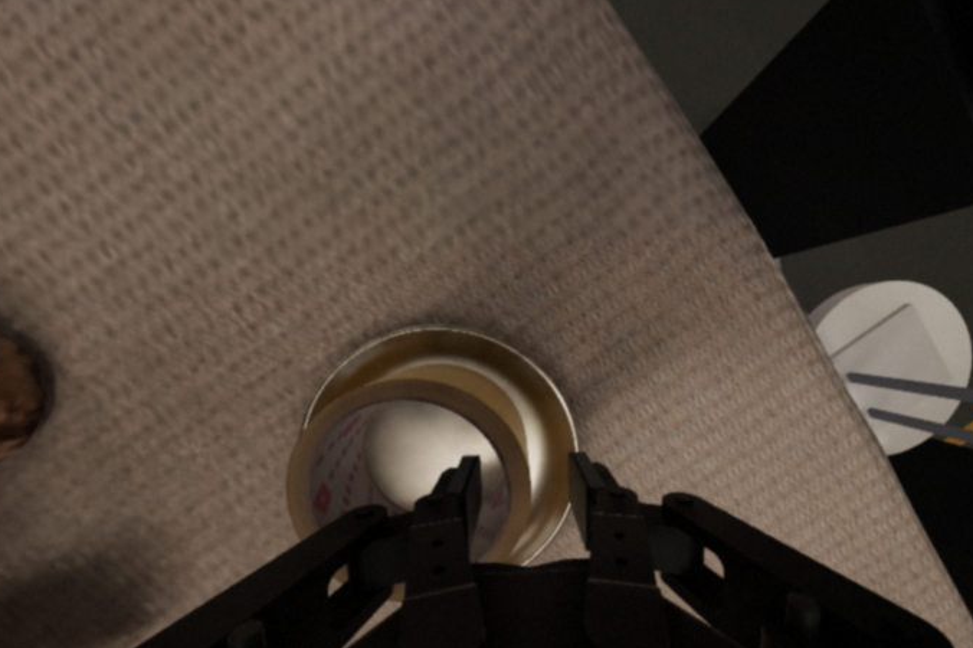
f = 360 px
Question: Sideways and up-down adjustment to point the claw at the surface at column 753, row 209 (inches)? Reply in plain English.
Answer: Centering the claw on the surface at column 753, row 209 means moving it 8.8 inches to the right and 6.8 inches up.

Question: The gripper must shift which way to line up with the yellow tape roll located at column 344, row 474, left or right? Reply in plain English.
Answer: To reach the yellow tape roll located at column 344, row 474, the hand has to go left.

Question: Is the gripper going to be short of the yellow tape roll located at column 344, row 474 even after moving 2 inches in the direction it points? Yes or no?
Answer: no

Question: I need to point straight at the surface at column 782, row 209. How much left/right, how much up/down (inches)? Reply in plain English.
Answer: The horizontal and vertical correction to target the surface at column 782, row 209 is 9.0 inches to the right and 6.4 inches up.

